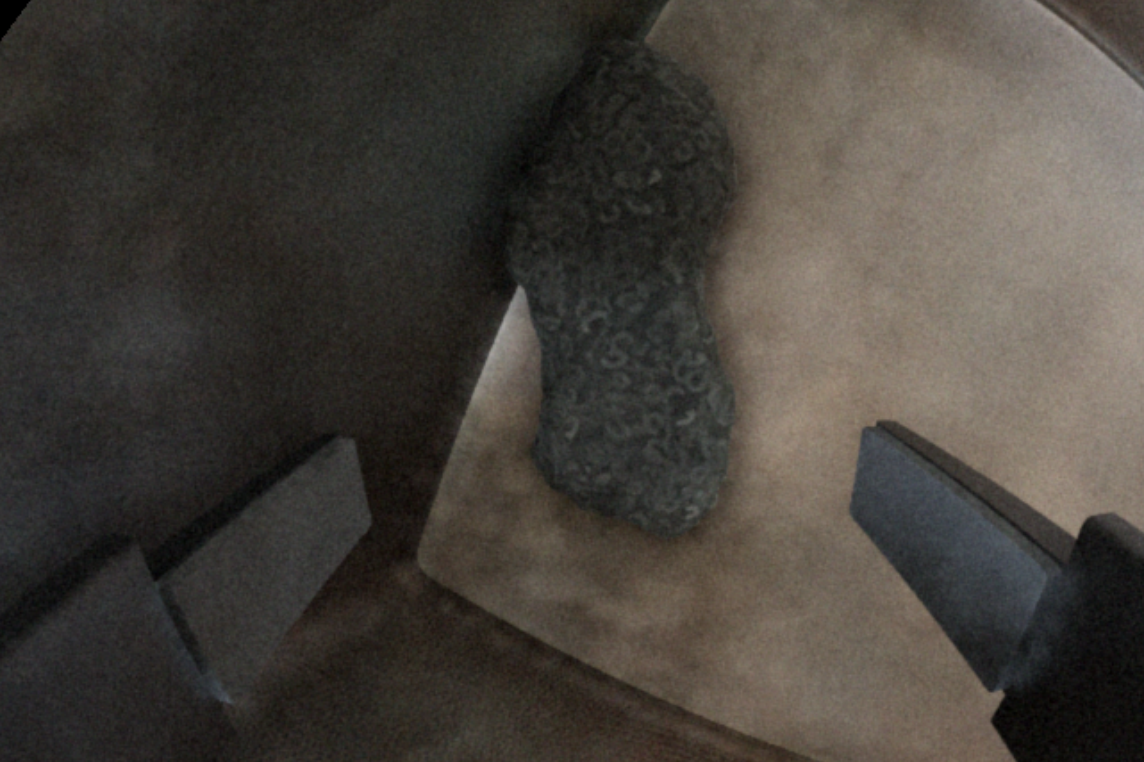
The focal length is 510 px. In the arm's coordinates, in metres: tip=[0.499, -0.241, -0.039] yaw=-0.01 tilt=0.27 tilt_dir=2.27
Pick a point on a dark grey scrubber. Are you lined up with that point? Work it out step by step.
Dark grey scrubber: at (625, 304)
Spot straight below the gripper: (640, 440)
Offset right in the image ≈ -0.002 m
Offset up in the image ≈ 0.034 m
Image right, in the arm's axes = (cos(yaw), sin(yaw)) = (cos(-0.01), sin(-0.01)) = (1.000, -0.010)
Image up, in the arm's axes = (-sin(yaw), cos(yaw)) = (0.010, 1.000)
Move = offset right × image right + offset up × image up = -0.002 × (1.000, -0.010) + 0.034 × (0.010, 1.000) = (-0.002, 0.034) m
Target = tip + move = (0.499, -0.241) + (-0.002, 0.034) = (0.497, -0.207) m
Distance to move = √((-0.002)² + 0.034²) = 0.034 m
Lined up (within 0.02 m)? 0.034 ≥ 0.02, so no
